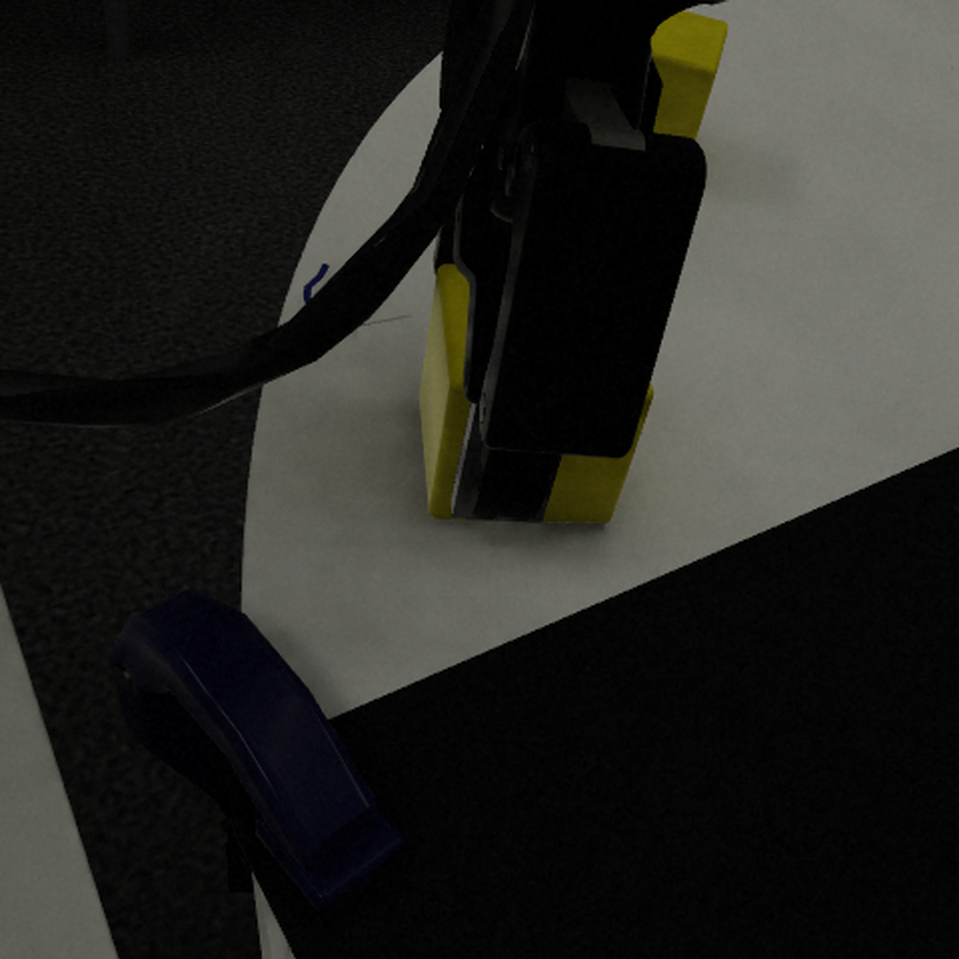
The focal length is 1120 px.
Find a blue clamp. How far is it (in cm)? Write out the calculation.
Pixel: (304, 784)
Edges: (153, 606), (339, 902)
Size in the image = √((339 − 153)² + (902 − 606)²) = 350 px
Real size ≈ 7.3 cm
Depth = focal length × real size / size in the image = 1120 × 7.3 / 350 = 23.4 cm
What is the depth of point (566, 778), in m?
0.25
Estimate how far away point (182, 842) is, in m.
1.01
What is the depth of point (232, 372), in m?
0.14
